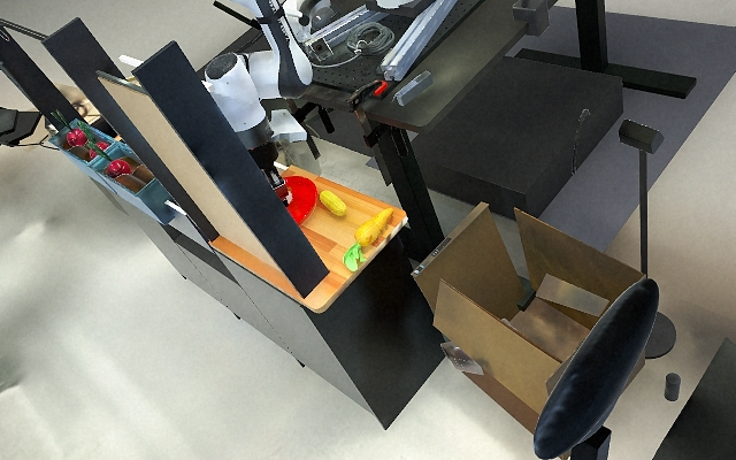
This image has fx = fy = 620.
- the yellow corn at (327, 198) camera range: 1.36 m
- depth offset the red radish at (115, 170) relative to the carrot at (363, 232): 0.25 m
- depth to the surface at (323, 427): 1.68 m
- the surface at (429, 289) camera distance: 1.48 m
